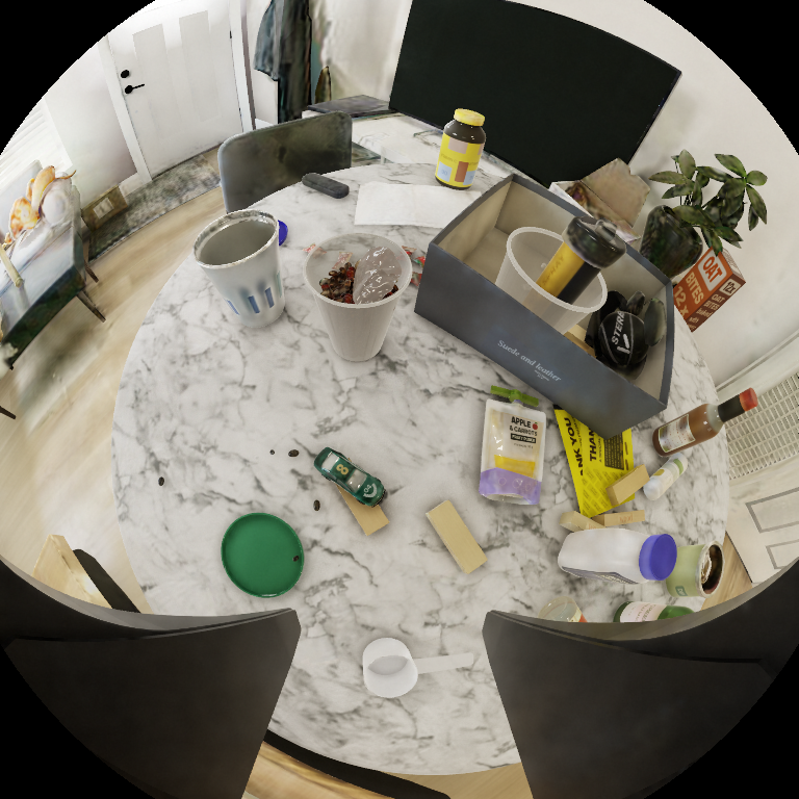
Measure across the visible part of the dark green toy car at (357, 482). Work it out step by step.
Real span ≈ 7.3 cm
Edges: (317, 454), (381, 499)
Apparent span = sqrt((381 - 317)^2 + (499 - 454)^2) = 78 px
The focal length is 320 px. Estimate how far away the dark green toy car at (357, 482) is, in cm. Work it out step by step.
Depth = focal length * real span / apparent span = 320 * 7.3 / 78 = 29.9 cm
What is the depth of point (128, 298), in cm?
122.3
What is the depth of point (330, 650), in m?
0.24
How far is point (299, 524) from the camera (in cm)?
29.1
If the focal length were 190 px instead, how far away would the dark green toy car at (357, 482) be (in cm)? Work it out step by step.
Depth = focal length * real span / apparent span = 190 * 7.3 / 78 = 17.8 cm
